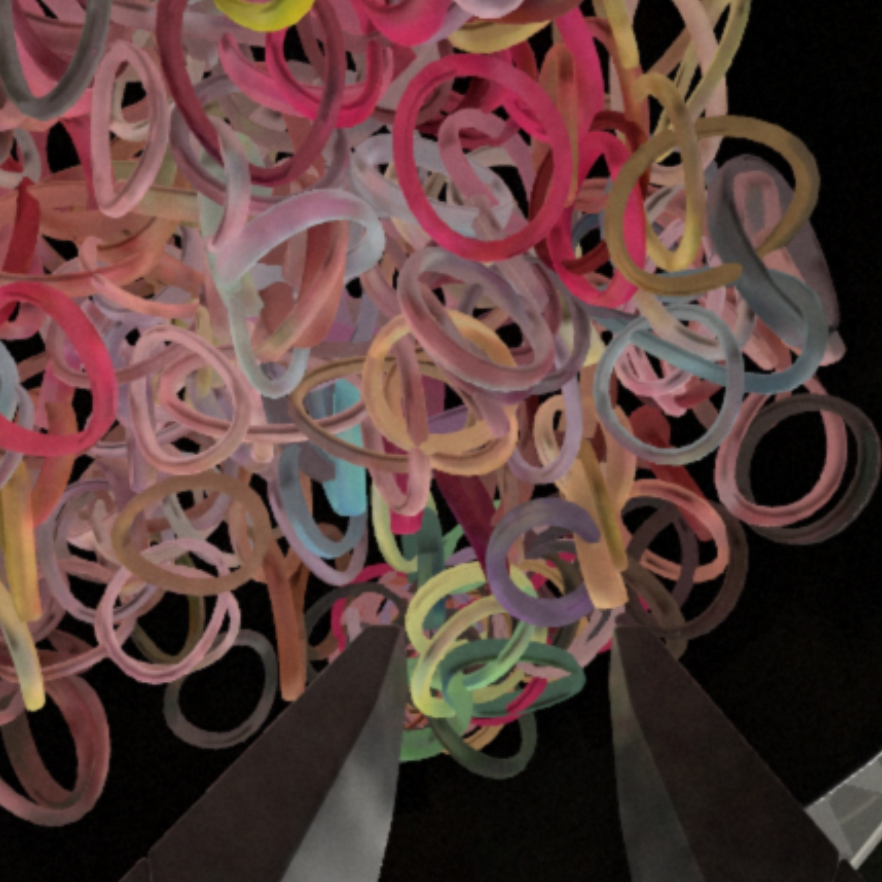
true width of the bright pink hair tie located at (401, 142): 1.9 cm
